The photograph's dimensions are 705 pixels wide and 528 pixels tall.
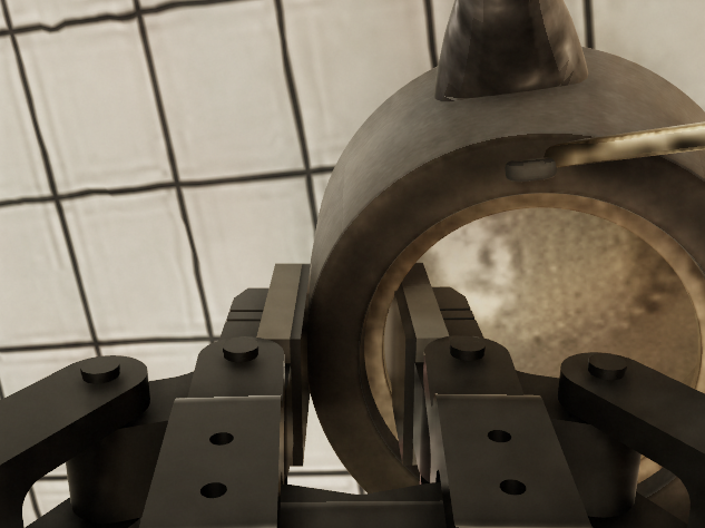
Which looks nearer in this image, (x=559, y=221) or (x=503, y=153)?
(x=503, y=153)

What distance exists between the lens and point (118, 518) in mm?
111

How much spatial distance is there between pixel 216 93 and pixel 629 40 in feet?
0.351

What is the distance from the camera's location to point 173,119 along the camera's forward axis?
0.229m

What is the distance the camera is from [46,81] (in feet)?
0.761

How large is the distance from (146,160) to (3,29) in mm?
52

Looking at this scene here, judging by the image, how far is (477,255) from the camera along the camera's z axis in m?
0.186

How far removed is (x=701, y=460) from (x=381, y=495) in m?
0.036

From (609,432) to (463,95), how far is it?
0.067 metres

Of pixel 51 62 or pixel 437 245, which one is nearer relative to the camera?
pixel 437 245

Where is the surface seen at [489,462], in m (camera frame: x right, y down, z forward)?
(0.014, 0.020, 0.082)

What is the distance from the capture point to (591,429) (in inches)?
4.25

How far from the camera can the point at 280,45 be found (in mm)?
216

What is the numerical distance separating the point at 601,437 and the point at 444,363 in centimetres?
2.2

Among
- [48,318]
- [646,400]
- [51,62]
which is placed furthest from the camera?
[48,318]

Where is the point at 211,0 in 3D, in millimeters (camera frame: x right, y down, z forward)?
(-37, -69, 216)

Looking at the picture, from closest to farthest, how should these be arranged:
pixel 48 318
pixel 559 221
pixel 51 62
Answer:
pixel 559 221 → pixel 51 62 → pixel 48 318

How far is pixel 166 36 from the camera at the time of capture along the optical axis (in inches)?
8.70

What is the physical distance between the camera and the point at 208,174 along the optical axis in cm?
23.2

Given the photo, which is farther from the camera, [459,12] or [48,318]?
[48,318]

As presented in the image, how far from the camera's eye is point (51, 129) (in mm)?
236

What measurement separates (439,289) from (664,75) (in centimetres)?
9.3

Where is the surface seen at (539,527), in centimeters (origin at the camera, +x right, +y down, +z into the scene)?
(1.6, 2.3, 7.2)
